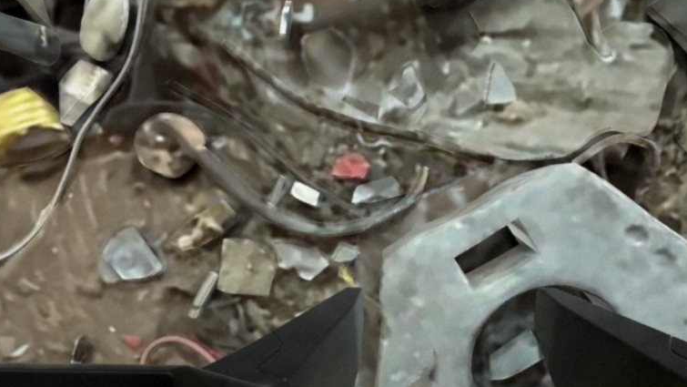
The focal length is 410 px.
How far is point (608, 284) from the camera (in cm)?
18.0
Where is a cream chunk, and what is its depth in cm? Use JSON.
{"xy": [111, 21], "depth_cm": 19.8}
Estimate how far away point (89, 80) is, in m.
0.202
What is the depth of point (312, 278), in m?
0.224
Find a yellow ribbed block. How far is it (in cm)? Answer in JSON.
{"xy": [23, 127], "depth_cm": 20.2}
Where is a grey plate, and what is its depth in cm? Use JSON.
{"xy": [438, 317], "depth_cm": 18.4}
